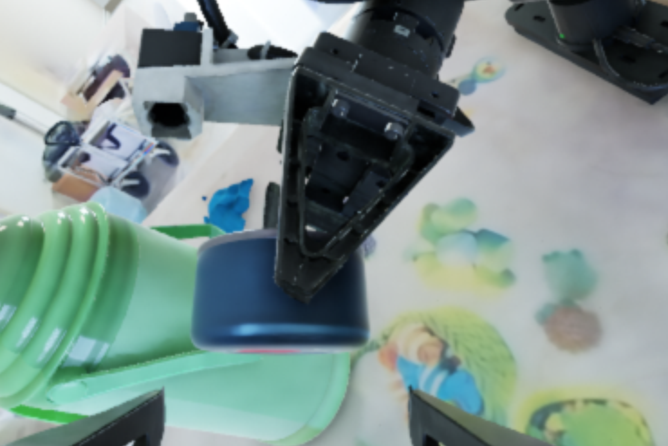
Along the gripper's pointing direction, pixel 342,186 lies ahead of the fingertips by 8.2 centimeters.
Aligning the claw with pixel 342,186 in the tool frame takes 3.1 centimeters right and 7.6 centimeters up.
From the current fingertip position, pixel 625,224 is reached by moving 28.0 centimeters right, 3.2 centimeters up and 19.7 centimeters forward.
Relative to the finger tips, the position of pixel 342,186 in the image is higher.
